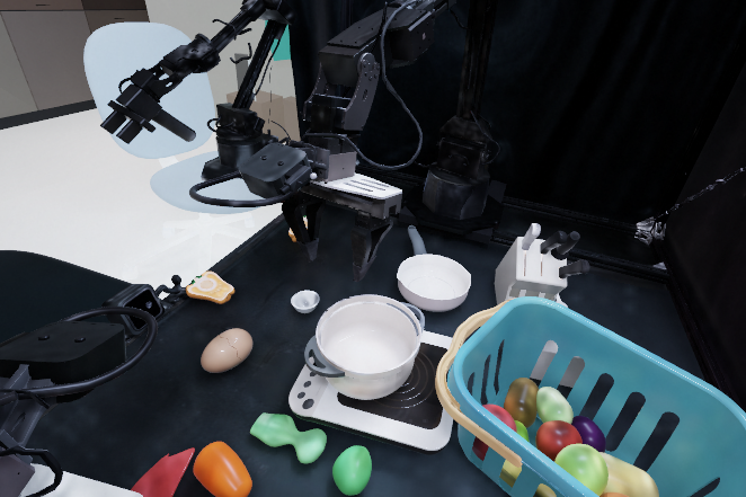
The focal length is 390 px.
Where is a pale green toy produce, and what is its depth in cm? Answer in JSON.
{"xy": [556, 407], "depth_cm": 41.7}
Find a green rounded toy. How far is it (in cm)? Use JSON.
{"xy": [352, 478], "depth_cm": 35.4}
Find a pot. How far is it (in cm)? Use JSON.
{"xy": [371, 347], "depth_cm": 47.7}
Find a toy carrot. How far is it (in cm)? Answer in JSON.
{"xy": [218, 468], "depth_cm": 34.8}
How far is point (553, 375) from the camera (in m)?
0.45
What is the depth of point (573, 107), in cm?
80.9
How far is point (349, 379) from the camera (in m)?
0.40
